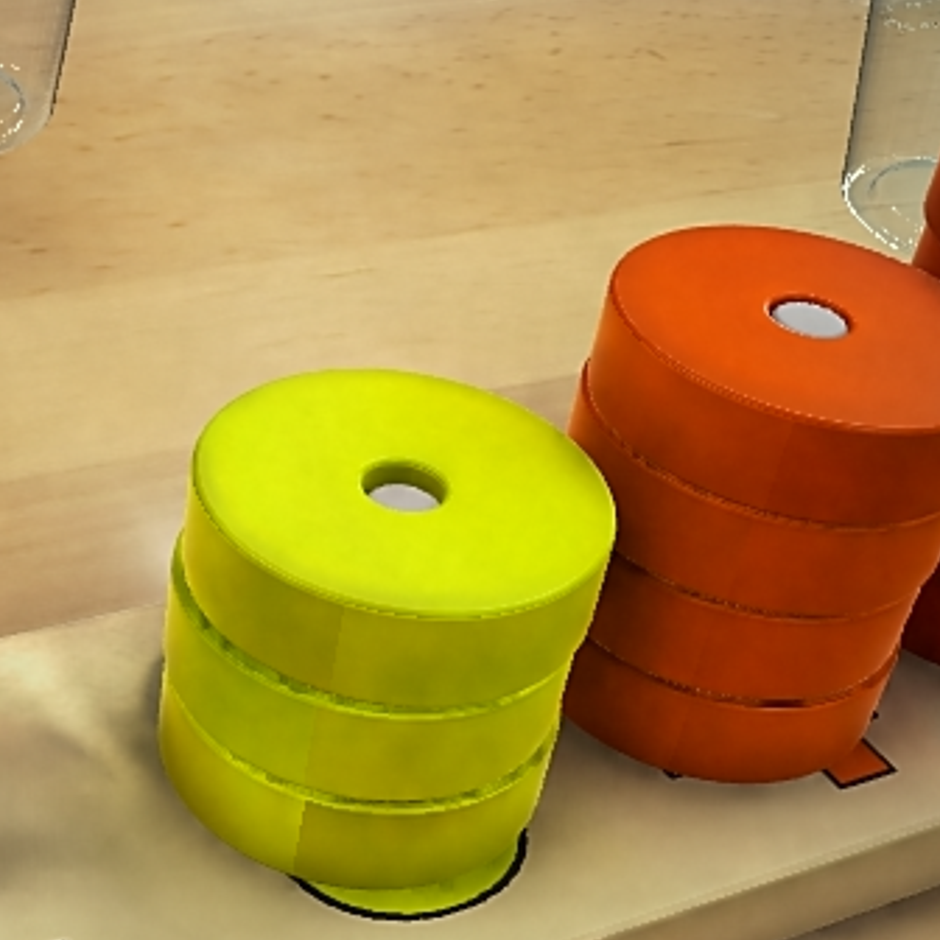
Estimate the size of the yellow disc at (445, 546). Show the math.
Physical size: about 3.5 cm
Opposite edges: (187, 503), (603, 573)
Size in the image = sqrt((603 - 187)^2 + (573 - 503)^2) = 422 px
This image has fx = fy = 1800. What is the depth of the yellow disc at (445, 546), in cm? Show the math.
Depth = focal length * physical size / size in the image = 1800 * 3.5 / 422 = 14.9 cm
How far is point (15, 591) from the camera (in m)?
0.206
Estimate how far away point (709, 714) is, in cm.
16.9
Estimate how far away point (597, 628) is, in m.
0.172
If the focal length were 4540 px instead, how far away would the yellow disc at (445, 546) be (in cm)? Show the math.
Depth = focal length * physical size / size in the image = 4540 * 3.5 / 422 = 37.7 cm
